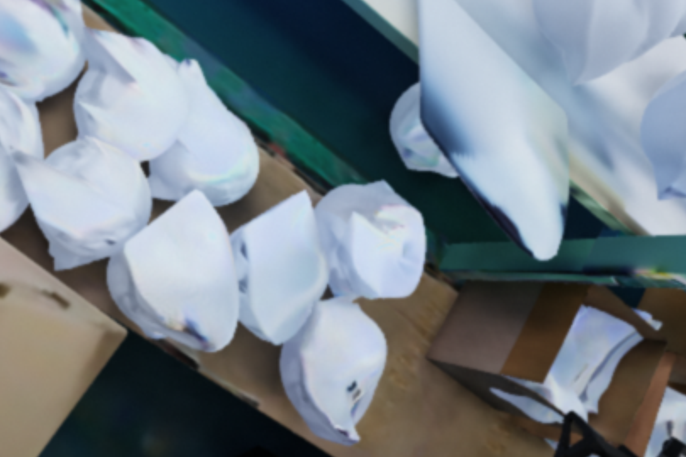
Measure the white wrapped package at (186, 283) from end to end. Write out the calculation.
True span: about 17.8 cm
Edges: (144, 228), (230, 340)
Span in pixels = sqrt((230 - 144)^2 + (340 - 228)^2) = 141 px
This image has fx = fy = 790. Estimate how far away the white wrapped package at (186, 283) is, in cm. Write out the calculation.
Depth = focal length * true span / span in pixels = 790 * 17.8 / 141 = 99.7 cm
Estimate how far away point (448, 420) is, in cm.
135.0
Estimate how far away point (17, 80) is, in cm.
98.0
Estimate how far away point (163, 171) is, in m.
1.073
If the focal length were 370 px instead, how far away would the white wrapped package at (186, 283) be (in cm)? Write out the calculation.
Depth = focal length * true span / span in pixels = 370 * 17.8 / 141 = 46.7 cm
